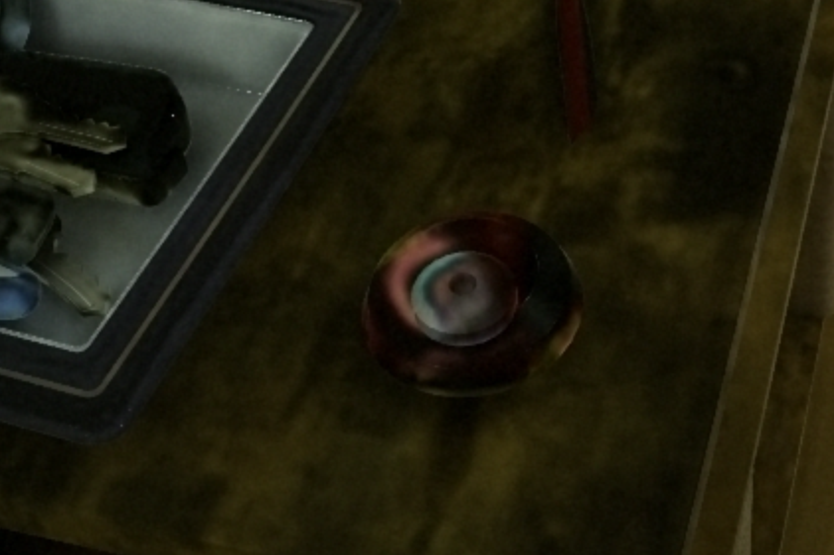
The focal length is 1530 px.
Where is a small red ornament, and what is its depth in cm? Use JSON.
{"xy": [487, 303], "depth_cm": 31.3}
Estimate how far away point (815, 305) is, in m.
1.122
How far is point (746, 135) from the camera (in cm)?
38.6
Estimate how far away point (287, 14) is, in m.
0.391
